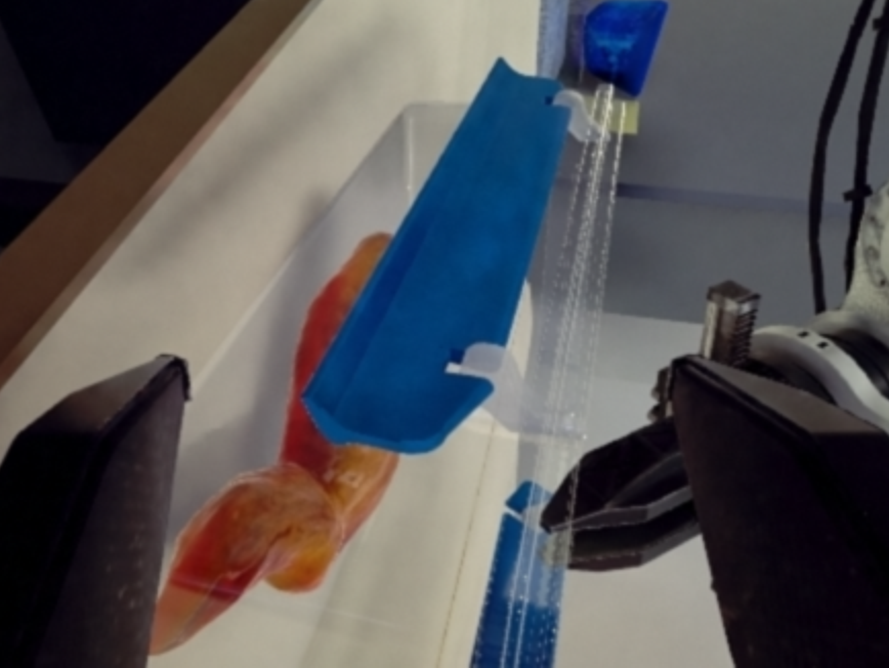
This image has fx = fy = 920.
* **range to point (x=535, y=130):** 204 mm
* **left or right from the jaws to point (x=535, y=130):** right
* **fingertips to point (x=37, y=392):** 46 mm
